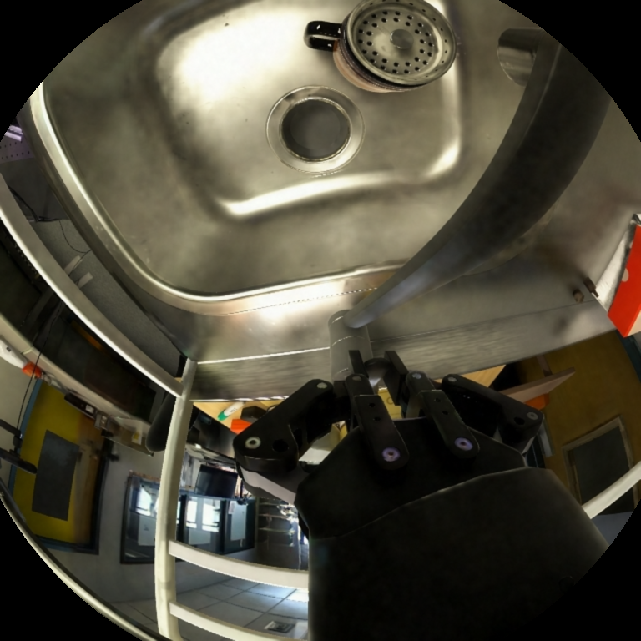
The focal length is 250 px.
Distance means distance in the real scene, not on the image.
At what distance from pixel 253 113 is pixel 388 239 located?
22.3cm

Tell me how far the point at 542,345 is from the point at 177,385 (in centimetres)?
51.6

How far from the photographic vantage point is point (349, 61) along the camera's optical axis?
0.399 ft

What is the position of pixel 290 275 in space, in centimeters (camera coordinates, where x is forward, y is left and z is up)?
(24.6, 2.9, 4.4)

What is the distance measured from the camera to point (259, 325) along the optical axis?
0.961 feet

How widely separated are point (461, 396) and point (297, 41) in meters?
0.363

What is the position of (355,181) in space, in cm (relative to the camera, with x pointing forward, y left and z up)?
(29.6, -4.7, 18.2)

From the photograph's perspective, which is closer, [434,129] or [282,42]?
[282,42]

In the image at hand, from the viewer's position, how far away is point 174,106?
195mm

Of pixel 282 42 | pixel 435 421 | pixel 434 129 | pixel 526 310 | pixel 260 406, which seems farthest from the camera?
pixel 260 406

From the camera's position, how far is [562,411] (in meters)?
0.789

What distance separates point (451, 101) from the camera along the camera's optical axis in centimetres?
19.4

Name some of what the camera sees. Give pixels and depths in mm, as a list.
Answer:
- faucet spout (482, 224): 58 mm

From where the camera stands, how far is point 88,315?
0.187 m

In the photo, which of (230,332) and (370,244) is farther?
(230,332)

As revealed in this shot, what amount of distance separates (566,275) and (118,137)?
566 millimetres

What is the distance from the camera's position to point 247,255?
287mm

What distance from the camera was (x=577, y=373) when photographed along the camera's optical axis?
70.1 centimetres
